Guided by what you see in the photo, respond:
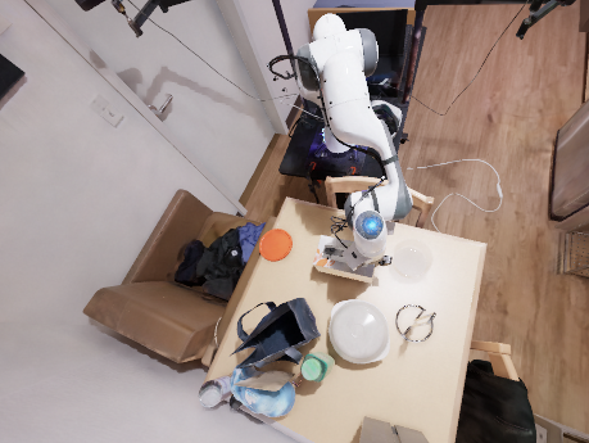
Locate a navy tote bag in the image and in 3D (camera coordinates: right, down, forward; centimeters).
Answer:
[291,328], at (0.4, 43.7, 92.5)

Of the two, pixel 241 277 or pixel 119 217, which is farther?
pixel 119 217

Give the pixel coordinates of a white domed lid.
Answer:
[359, 337]

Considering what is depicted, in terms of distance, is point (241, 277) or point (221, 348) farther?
point (241, 277)

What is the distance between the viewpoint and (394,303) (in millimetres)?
849

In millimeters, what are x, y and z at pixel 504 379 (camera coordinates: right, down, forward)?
(629, 471, 580)

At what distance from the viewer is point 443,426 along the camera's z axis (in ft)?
2.101

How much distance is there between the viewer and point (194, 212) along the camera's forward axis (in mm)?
1653

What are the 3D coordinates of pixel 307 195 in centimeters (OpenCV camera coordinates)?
(15.1, -19.7, 213.3)

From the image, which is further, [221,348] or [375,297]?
[221,348]

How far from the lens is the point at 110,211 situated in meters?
1.306

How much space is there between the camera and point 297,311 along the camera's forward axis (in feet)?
2.567

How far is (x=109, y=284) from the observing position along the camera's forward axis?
1.367 metres

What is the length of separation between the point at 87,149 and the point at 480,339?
227.2 cm

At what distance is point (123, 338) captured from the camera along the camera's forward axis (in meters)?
1.285

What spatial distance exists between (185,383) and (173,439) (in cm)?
37.9

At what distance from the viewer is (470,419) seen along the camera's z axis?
67.2 cm

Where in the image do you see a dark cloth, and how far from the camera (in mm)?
(190,265), 1467 mm

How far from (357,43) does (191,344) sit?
45.49 inches

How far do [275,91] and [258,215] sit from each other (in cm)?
106.3
